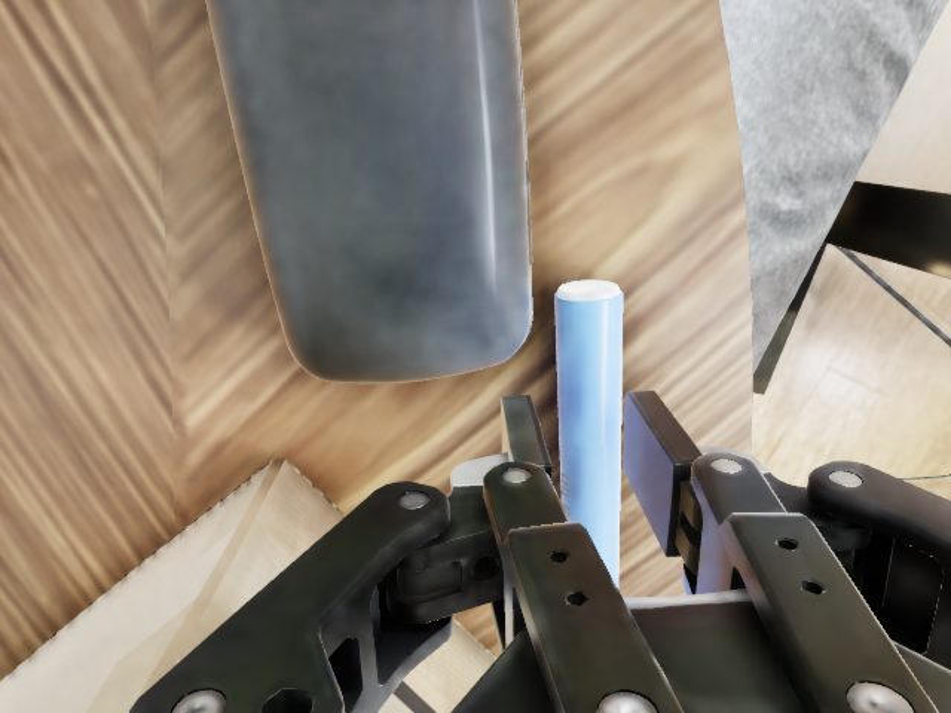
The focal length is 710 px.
Question: In the wrist camera image, what side-to-side and up-down translation aligns the tool tip with the blue highlighter at pixel (593, 477)? Round it. Say it as you would aloud.
Answer: One centimetre right; two centimetres down

Question: Which is nearer to the fingers' tips: point (639, 216) or point (489, 639)?
Answer: Point (639, 216)

Question: What forward advance puts the fingertips level with point (730, 312)? Round it. Say it as you would aloud.
Answer: Three centimetres

Question: Left of the end effector or right of it, where's point (730, 312)?
Answer: Right

